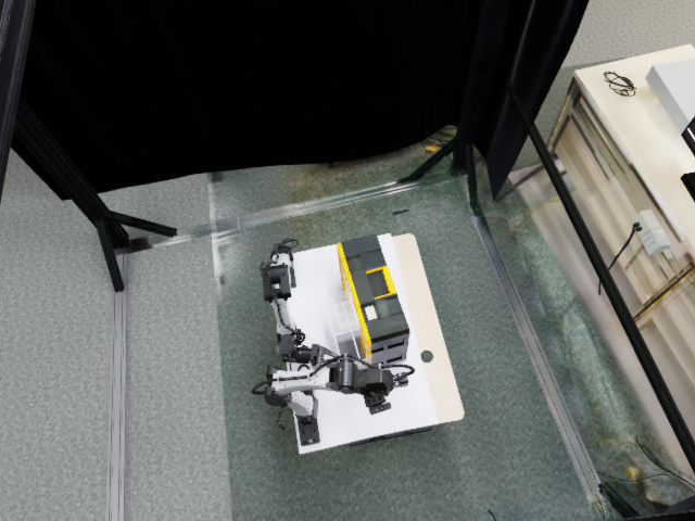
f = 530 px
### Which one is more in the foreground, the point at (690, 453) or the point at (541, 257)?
the point at (690, 453)

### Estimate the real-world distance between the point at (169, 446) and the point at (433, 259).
1.59 metres

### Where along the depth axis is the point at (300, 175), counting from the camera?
3.18 metres

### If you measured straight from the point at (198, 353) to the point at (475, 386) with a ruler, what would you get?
1.36 metres

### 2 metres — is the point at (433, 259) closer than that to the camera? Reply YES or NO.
NO

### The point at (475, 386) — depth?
2.53 metres

